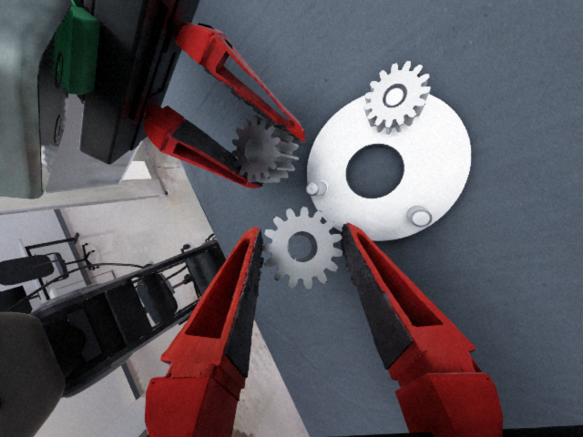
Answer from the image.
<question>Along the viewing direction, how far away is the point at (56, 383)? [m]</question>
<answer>About 0.269 m</answer>
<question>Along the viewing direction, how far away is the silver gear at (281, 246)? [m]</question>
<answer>About 0.090 m</answer>
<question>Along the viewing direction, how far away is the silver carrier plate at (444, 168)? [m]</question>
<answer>About 0.143 m</answer>
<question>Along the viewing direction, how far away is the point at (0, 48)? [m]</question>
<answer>About 0.028 m</answer>
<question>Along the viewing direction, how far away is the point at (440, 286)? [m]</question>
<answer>About 0.167 m</answer>
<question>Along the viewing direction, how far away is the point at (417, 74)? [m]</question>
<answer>About 0.121 m</answer>
